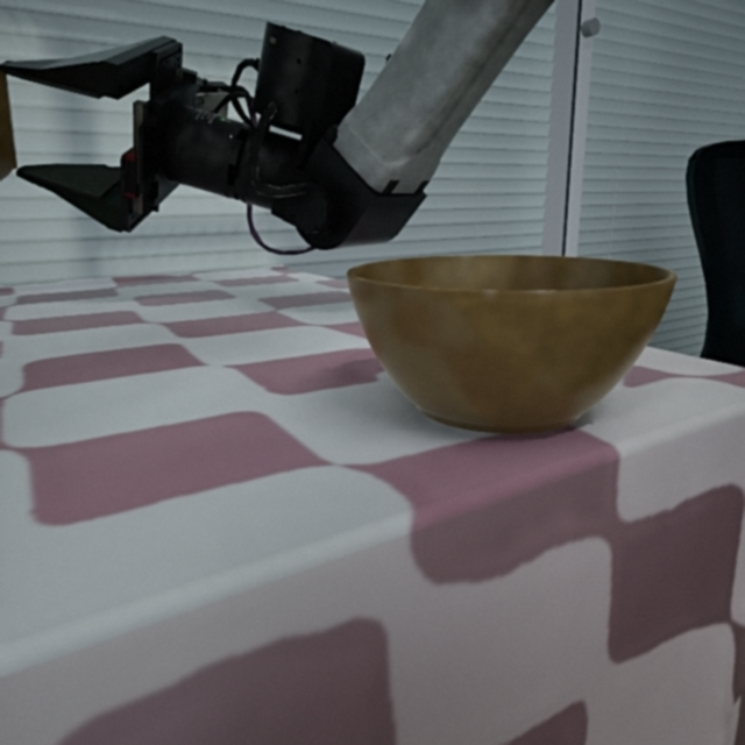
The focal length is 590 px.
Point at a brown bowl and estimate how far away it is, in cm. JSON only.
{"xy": [472, 328], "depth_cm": 17.6}
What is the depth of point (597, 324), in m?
0.174
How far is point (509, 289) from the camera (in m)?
0.278
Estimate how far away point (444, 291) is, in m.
0.174
